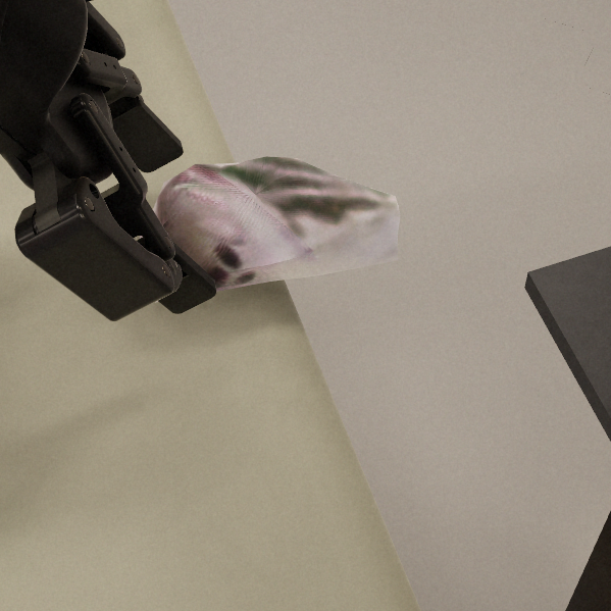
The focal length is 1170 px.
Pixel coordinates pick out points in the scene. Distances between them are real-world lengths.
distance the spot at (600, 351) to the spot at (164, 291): 0.188 m.
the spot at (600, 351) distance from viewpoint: 0.487 m.
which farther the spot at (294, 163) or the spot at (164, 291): The spot at (294, 163).
